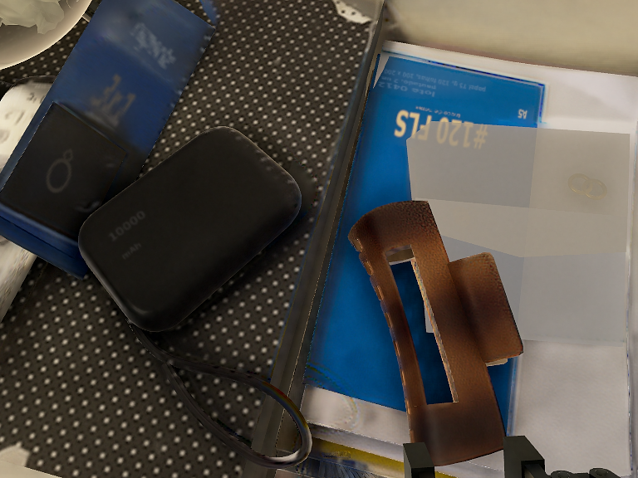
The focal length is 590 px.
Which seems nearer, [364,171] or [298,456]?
[298,456]

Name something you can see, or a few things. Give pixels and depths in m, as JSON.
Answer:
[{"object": "translucent rectangular sheet", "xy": [546, 192], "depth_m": 0.284}, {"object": "black power bank", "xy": [212, 218], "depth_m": 0.236}]

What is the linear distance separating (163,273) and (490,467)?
0.16 m

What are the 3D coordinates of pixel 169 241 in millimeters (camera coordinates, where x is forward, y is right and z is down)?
(231, -59, 1)

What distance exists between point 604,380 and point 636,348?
0.99 inches

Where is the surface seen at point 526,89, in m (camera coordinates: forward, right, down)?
(0.311, 0.109, -0.079)

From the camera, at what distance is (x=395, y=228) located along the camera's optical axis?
0.25m

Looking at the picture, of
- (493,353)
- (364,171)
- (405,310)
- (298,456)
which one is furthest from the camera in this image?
(364,171)

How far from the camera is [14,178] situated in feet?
0.77

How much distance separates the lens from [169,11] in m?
0.29

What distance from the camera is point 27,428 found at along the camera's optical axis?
0.22 meters

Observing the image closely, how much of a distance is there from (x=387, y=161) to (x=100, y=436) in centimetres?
18.0

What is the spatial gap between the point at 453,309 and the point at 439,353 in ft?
0.12

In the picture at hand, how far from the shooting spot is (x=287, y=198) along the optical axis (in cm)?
24.0

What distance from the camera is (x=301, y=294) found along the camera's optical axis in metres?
0.26

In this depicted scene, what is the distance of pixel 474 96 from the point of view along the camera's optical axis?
31.0 cm

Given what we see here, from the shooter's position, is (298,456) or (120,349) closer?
(298,456)

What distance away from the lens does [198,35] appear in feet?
0.99
